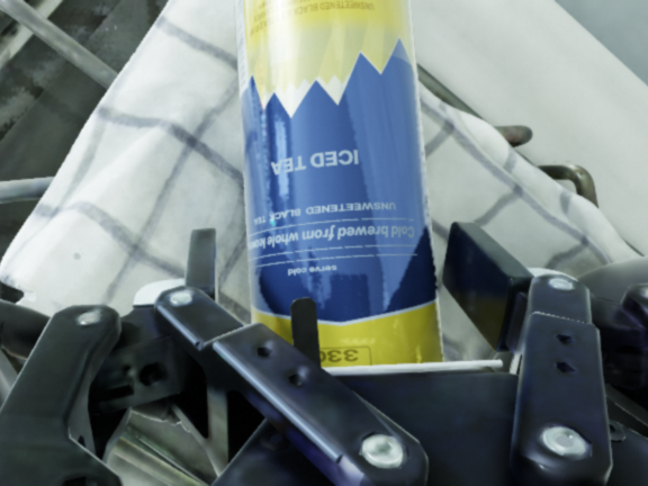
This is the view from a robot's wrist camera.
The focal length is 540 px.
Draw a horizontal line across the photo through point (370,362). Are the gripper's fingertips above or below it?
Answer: above
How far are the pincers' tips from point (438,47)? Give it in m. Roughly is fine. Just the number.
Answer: 0.15
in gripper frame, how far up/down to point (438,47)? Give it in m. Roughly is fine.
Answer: up 0.05
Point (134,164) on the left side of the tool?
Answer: yes
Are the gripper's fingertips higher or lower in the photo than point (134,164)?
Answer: lower
